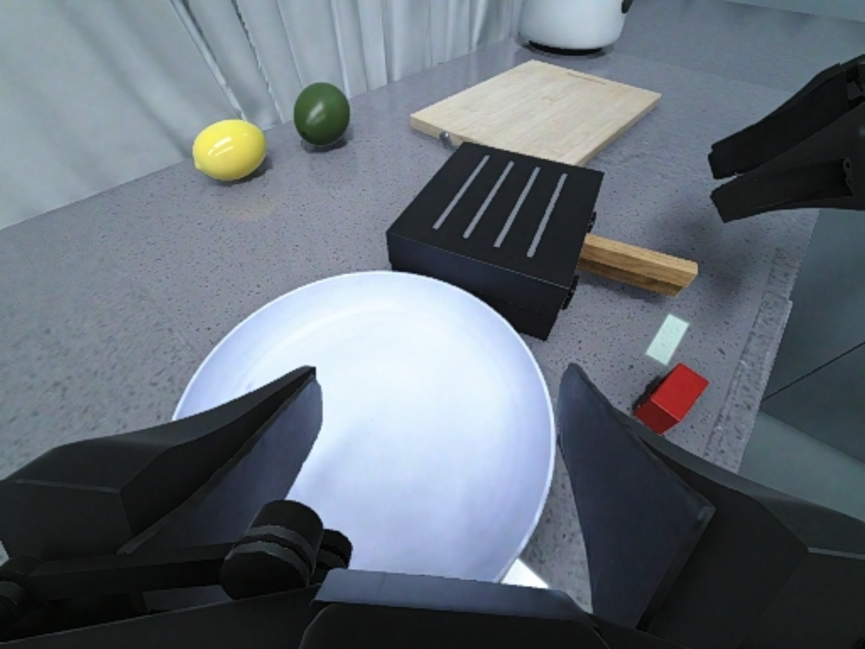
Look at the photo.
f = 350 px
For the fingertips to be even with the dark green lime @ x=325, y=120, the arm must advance 14 inches.
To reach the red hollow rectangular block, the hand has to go right.
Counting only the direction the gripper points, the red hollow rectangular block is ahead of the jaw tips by 4 inches.
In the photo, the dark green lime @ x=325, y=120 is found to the left of the gripper.
